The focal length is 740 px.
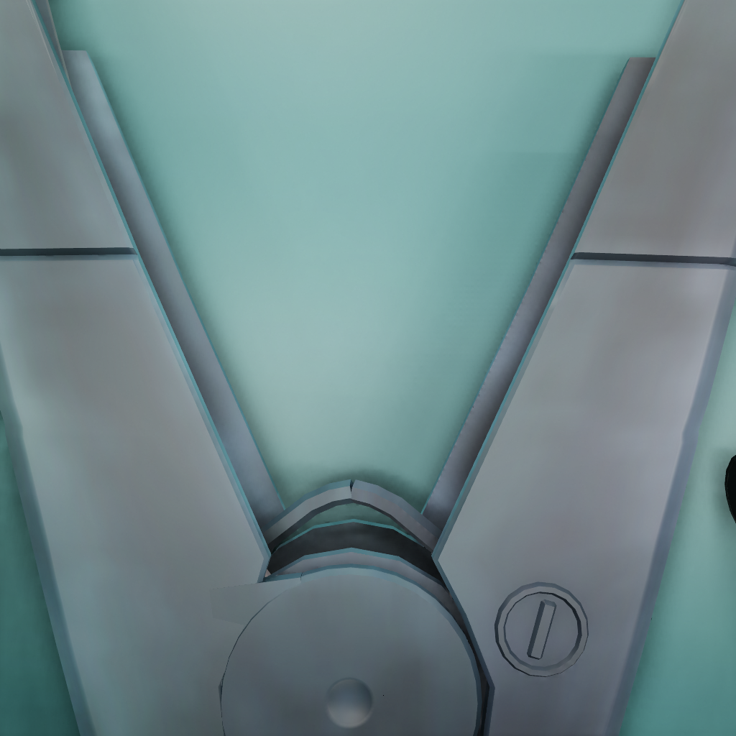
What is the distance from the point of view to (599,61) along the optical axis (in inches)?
3.56

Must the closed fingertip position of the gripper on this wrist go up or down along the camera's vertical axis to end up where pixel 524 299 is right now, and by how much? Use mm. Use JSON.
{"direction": "up", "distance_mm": 17}

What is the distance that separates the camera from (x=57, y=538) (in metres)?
0.07

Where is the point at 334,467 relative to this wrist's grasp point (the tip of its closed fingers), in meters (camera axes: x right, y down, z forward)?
(-0.003, 0.003, 0.001)

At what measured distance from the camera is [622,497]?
0.07 meters

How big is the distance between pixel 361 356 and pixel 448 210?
0.81 inches

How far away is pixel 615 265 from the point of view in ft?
0.23

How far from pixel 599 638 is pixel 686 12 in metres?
0.06

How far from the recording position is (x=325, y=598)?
6.9 cm

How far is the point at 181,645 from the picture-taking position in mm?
69

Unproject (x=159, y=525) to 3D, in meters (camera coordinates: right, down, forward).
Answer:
(-0.019, 0.015, 0.069)

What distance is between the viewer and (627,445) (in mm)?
69

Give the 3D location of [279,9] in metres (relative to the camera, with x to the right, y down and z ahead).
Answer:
(-0.011, -0.043, 0.090)

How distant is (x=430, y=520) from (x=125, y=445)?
3.7 cm

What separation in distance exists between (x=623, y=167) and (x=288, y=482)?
0.05m

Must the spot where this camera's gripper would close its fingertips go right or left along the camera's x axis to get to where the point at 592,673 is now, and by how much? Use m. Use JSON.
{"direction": "right", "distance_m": 0.022}

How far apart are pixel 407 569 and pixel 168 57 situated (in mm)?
66

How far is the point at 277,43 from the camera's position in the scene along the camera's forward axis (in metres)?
0.09

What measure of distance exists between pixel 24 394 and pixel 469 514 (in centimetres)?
4.3

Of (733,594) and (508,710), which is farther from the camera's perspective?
(733,594)

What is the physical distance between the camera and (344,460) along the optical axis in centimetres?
9.0

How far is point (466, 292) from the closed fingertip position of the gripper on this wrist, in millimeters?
23

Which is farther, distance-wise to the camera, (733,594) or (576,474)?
(733,594)

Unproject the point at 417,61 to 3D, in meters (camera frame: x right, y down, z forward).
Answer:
(0.006, -0.037, 0.090)
